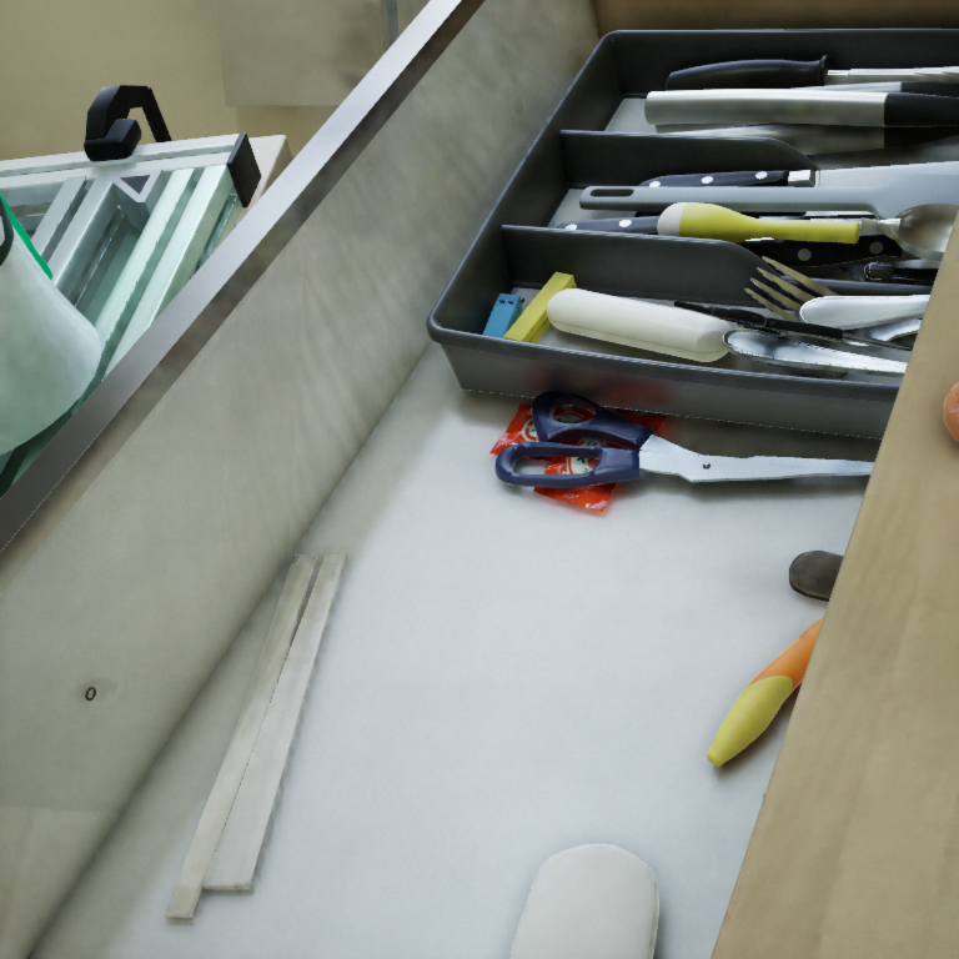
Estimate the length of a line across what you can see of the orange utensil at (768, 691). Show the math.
Real size: about 1.6 cm
Opposite edges: (753, 679), (782, 702)
Apparent size = sqrt((782 - 753)^2 + (702 - 679)^2) = 37 px
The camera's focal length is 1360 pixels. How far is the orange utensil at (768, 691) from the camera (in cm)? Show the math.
Depth = focal length * real size / apparent size = 1360 * 1.6 / 37 = 58.8 cm
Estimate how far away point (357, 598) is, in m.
0.687
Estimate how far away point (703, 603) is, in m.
0.640
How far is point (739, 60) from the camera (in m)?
0.920
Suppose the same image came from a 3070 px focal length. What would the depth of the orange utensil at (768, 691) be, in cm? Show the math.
Depth = focal length * real size / apparent size = 3070 * 1.6 / 37 = 132.8 cm
